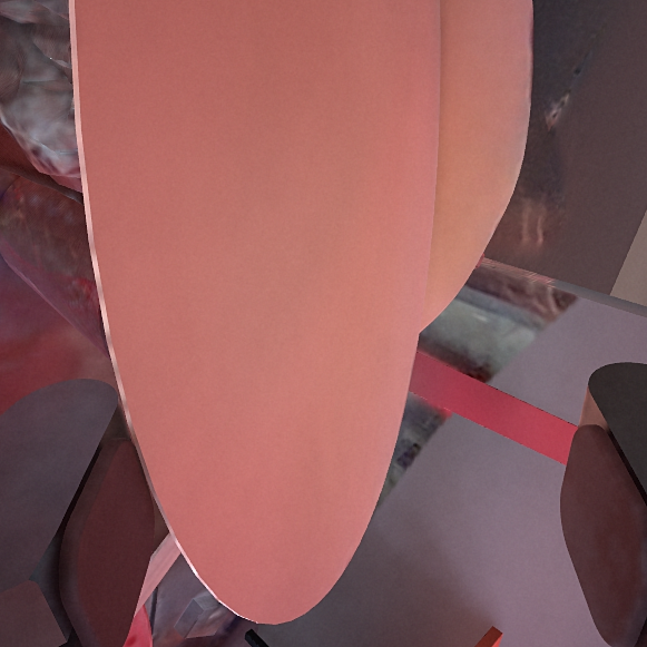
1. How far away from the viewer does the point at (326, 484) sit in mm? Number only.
227
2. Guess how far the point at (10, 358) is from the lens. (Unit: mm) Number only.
1084
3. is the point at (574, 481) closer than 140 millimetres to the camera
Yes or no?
yes
